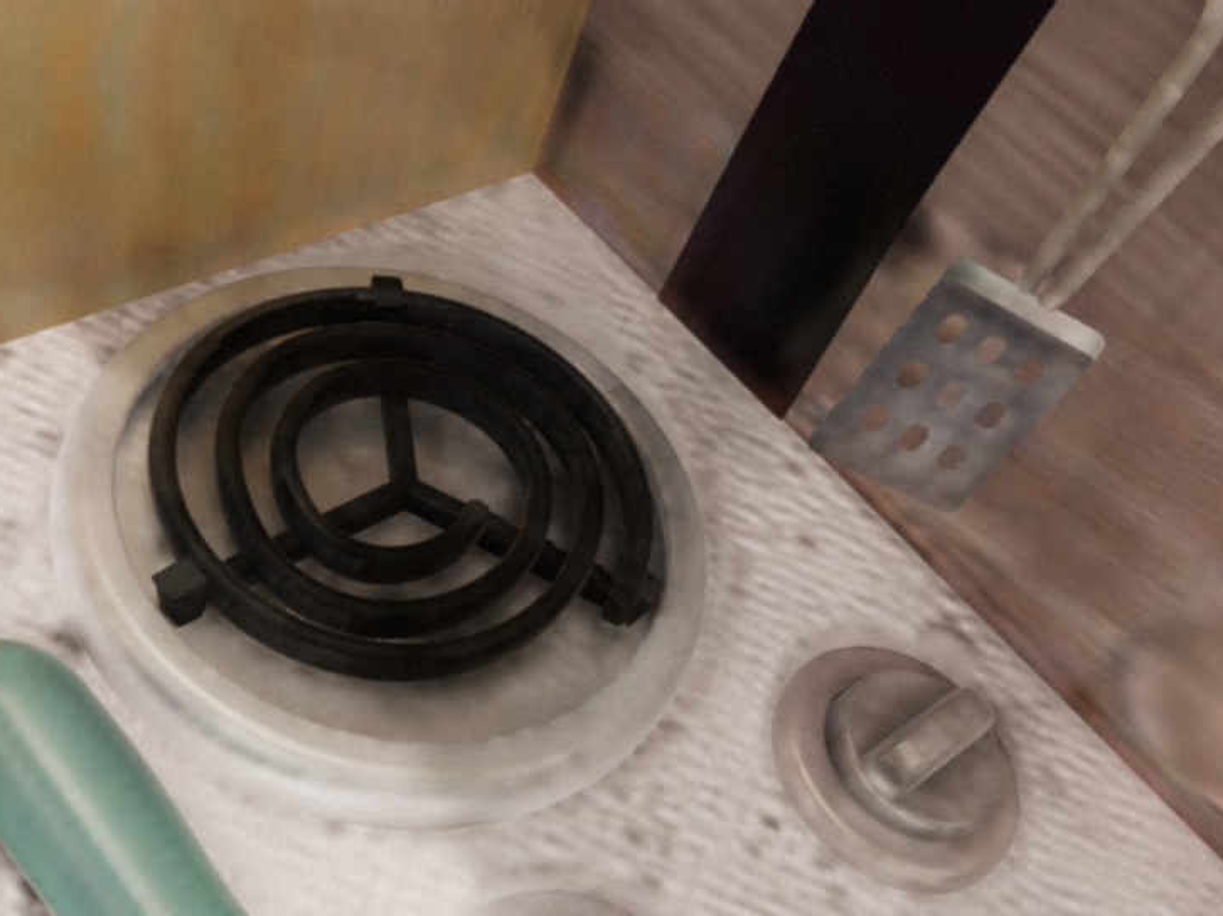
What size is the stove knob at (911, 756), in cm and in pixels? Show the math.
Actual size: about 3.6 cm
Endpoints: (828, 756), (998, 756)
Apparent size = 998 - 828 = 170 px
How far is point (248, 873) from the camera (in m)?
0.20
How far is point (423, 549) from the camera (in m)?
0.23
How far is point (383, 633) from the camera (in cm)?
22.0
